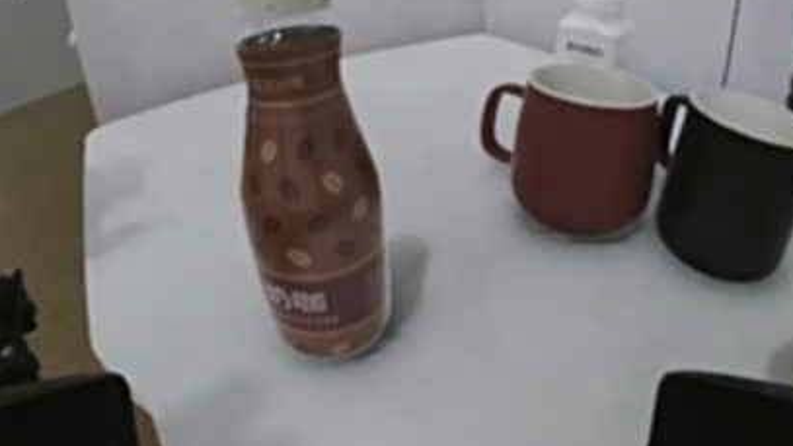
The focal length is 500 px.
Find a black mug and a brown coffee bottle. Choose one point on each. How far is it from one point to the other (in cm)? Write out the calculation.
Black mug: at (766, 172), depth ≈ 20.5 cm
Brown coffee bottle: at (289, 154), depth ≈ 16.2 cm
Difference across the image ≈ 22.4 cm
Depth difference = 20.5 − 16.2 = 4.3 cm
Total distance = √(difference across the image² + depth difference²) = √(22.4² + 4.3²) = 22.8 cm
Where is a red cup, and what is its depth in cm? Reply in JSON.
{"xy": [581, 174], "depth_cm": 25.3}
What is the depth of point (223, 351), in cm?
22.7
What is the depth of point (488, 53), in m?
0.641
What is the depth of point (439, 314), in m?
0.243
